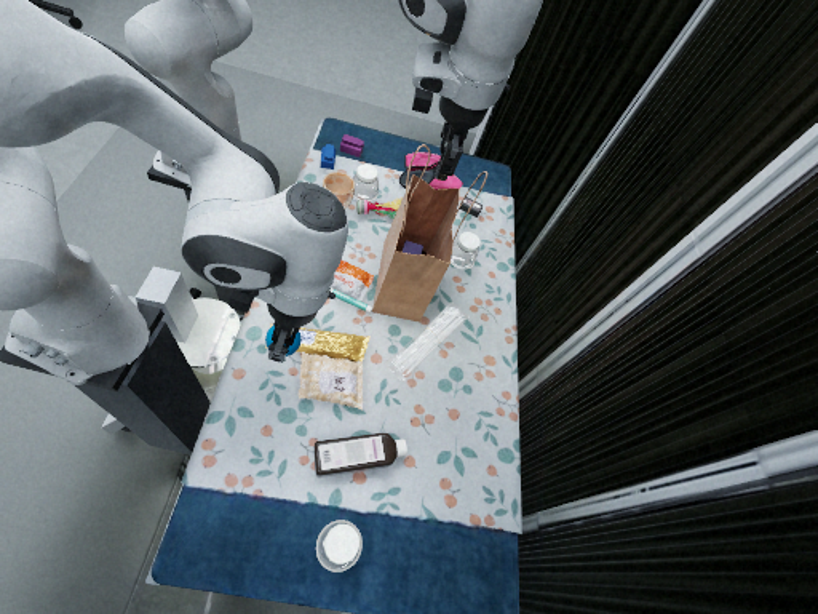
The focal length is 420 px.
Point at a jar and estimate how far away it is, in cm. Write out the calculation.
Position in the image: (321, 555)
Edges: (322, 529), (356, 562)
Apparent span = sqrt((356 - 322)**2 + (562 - 529)**2) = 47 px
Real span ~ 7.2 cm
Distance = focal length * real span / apparent span = 420 * 7.2 / 47 = 64.3 cm
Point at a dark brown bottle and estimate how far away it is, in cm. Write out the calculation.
Position in the image: (342, 462)
Edges: (314, 460), (397, 448)
Apparent span = sqrt((397 - 314)**2 + (460 - 448)**2) = 84 px
Real span ~ 15.0 cm
Distance = focal length * real span / apparent span = 420 * 15.0 / 84 = 75.0 cm
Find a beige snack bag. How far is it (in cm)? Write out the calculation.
Position in the image: (344, 376)
Edges: (300, 374), (362, 385)
Apparent span = sqrt((362 - 300)**2 + (385 - 374)**2) = 63 px
Real span ~ 12.5 cm
Distance = focal length * real span / apparent span = 420 * 12.5 / 63 = 83.3 cm
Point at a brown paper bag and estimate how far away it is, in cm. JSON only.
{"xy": [417, 290], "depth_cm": 88.0}
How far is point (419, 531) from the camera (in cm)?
75.0
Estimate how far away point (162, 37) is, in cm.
70.8
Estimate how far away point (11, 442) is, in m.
1.297
